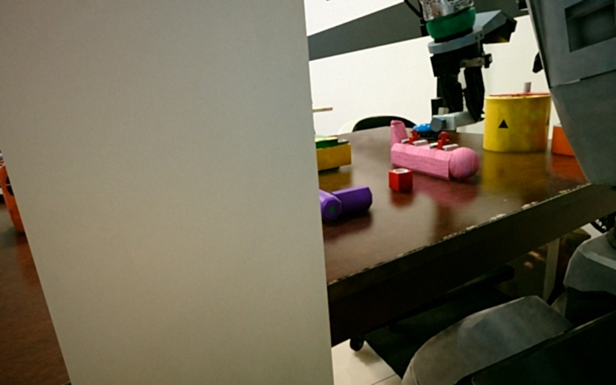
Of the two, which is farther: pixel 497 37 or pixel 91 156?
pixel 497 37

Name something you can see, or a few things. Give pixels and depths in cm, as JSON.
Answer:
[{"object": "drill", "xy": [336, 207], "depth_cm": 43.2}, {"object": "leg", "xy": [435, 165], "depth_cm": 57.4}, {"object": "block", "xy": [396, 176], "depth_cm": 52.1}]

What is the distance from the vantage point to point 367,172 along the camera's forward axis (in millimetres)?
651

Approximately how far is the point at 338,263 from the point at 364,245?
43 mm

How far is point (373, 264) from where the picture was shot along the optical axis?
325 mm

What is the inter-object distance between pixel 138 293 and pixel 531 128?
724 mm

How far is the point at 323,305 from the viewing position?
0.831ft

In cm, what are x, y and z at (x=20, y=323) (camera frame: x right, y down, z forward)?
(-21.2, 9.7, 27.8)

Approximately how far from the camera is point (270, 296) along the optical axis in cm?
23.2

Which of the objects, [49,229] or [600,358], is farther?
[600,358]

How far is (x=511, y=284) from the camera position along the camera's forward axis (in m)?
1.510

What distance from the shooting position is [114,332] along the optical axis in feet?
0.638

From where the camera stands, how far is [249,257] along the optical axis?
22.0cm

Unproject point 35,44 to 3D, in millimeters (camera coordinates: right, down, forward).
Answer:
(-112, -61, 155)

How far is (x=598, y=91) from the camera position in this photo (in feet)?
0.794

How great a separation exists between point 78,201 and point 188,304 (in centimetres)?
7.8

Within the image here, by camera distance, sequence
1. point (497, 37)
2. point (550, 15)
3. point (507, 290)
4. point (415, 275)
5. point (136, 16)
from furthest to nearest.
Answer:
point (507, 290)
point (497, 37)
point (415, 275)
point (550, 15)
point (136, 16)

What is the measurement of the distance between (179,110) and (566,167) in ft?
1.989
